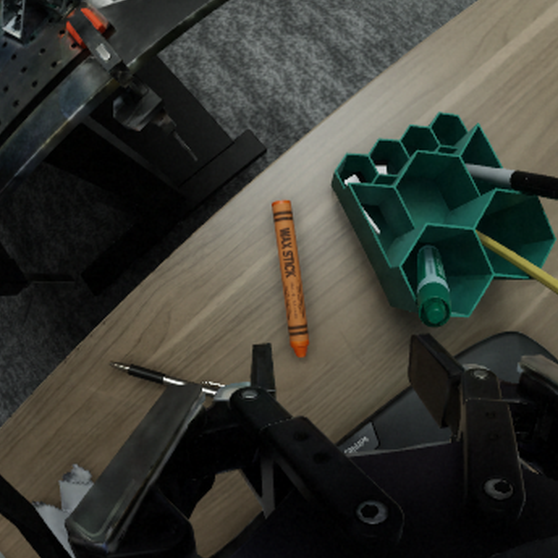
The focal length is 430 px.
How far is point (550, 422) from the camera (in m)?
0.11
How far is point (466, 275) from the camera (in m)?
0.27
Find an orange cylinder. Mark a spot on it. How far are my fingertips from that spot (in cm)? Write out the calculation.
Where the fingertips would meet: pixel (341, 356), depth ≈ 16.9 cm
Orange cylinder: pixel (283, 211), depth ≈ 31.2 cm
Ahead = object depth - fingertip depth = 31.2 - 16.9 = 14.3 cm
Right of the fingertips ≈ -1.4 cm
Down from the fingertips ≈ -8.3 cm
Straight-line distance = sqrt(ahead^2 + right^2 + down^2) = sqrt(14.3^2 + (-1.4)^2 + (-8.3)^2) = 16.6 cm
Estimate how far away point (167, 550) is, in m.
0.07
